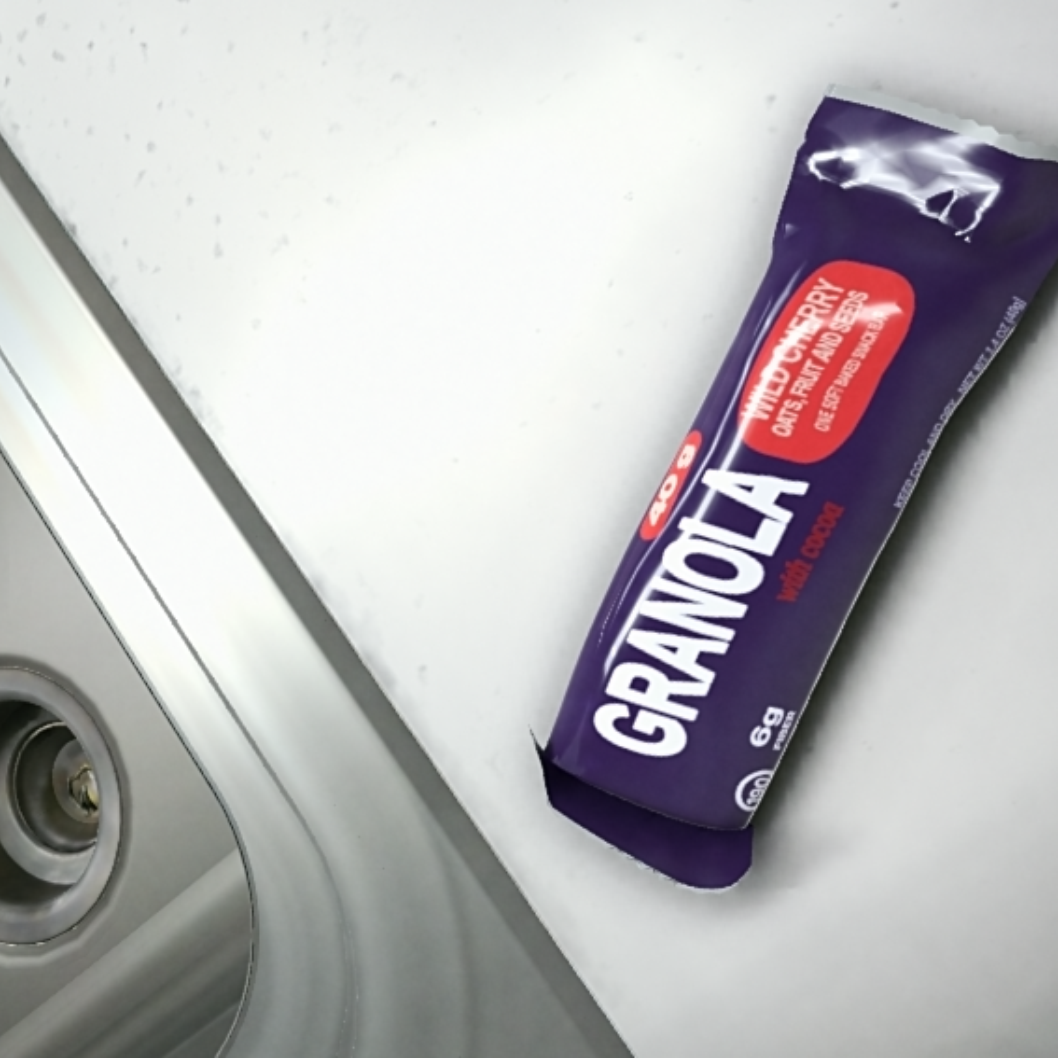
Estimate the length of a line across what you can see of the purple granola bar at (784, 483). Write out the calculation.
True size ≈ 14.4 cm
Edges: (601, 843), (971, 119)
Size in pixels = √((971 − 601)² + (843 − 119)²) = 813 px
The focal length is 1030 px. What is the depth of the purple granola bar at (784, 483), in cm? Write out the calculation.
Depth = focal length × true size ÷ size in pixels = 1030 × 14.4 ÷ 813 = 18.2 cm
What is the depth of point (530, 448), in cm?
21.5
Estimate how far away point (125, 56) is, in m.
0.251
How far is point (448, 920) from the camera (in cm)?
21.4
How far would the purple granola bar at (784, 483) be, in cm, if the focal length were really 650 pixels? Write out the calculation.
Depth = focal length × true size ÷ size in pixels = 650 × 14.4 ÷ 813 = 11.5 cm
